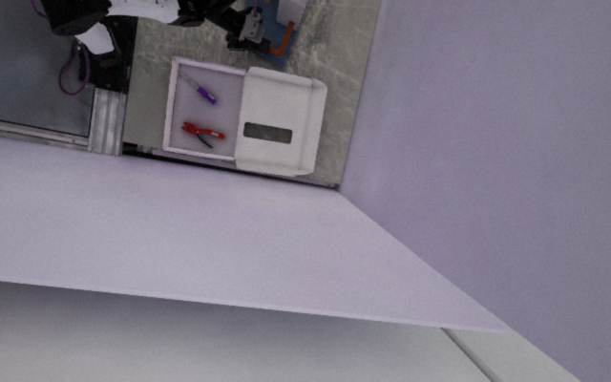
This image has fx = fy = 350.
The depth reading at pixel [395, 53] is 35.3 inches.
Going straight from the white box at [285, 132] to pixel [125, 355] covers 32.7 inches.
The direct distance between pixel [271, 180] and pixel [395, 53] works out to 22.1 inches.
